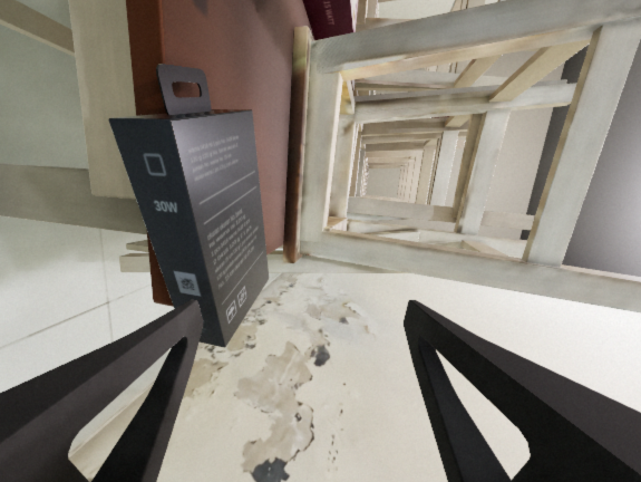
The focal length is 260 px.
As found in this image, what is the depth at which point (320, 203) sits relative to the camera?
0.420m

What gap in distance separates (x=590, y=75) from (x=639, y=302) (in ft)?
0.879

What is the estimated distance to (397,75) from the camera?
913 millimetres

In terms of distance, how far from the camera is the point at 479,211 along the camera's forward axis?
65.1 cm

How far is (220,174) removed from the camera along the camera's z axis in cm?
16.4

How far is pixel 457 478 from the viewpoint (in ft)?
0.257

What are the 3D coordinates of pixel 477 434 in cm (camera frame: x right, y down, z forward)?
(4.8, 6.1, 8.4)

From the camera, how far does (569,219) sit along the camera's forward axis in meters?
0.346

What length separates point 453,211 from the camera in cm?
69.4

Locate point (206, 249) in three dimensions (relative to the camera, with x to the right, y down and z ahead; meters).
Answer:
(-0.072, 0.006, 0.157)

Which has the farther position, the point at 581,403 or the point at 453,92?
the point at 453,92

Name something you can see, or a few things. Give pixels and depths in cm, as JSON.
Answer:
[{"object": "dark grey box", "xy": [190, 220], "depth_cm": 14.4}]

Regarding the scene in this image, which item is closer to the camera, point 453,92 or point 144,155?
point 144,155

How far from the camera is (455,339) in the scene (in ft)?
0.258

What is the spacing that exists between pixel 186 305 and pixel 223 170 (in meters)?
0.099

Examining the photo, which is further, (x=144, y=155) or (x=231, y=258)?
(x=231, y=258)

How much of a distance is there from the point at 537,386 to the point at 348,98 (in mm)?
576

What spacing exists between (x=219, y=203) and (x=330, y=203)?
1.770 feet
